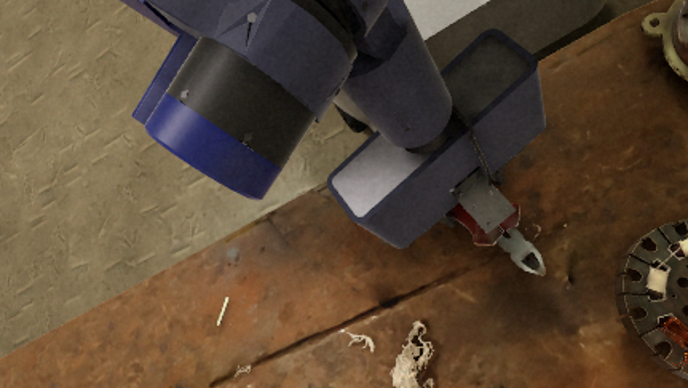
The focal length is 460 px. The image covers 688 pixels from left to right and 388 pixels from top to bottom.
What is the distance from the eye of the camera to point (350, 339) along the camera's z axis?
1.572 ft

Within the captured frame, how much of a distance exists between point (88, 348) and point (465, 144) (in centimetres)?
55.1

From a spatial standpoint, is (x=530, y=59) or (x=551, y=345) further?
(x=551, y=345)

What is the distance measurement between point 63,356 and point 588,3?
0.98m

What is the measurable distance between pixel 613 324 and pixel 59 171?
138.4 cm

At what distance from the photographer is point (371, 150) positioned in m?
0.32

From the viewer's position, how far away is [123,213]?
1201mm

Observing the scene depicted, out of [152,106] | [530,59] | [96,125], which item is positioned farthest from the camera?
[96,125]

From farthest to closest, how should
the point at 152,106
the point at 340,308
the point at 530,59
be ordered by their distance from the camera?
the point at 340,308 > the point at 530,59 > the point at 152,106

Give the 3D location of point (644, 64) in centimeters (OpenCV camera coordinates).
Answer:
(27.9, -11.8, 44.2)

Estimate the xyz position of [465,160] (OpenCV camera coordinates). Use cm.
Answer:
(8.2, -2.2, 31.5)

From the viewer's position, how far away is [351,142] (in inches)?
40.74

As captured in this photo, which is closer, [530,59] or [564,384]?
[530,59]

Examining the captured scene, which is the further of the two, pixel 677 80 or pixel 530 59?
pixel 677 80

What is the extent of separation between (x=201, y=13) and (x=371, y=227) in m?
0.18

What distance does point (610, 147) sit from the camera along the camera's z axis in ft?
1.43

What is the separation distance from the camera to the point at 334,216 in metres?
0.51

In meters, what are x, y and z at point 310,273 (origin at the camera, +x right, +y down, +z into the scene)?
(-0.037, 0.090, 0.506)

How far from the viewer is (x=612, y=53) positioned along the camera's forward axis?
45.2 cm

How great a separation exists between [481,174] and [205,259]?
354mm

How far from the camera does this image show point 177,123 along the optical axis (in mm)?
162

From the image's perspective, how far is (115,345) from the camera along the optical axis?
1.870ft

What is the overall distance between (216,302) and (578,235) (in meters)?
0.40
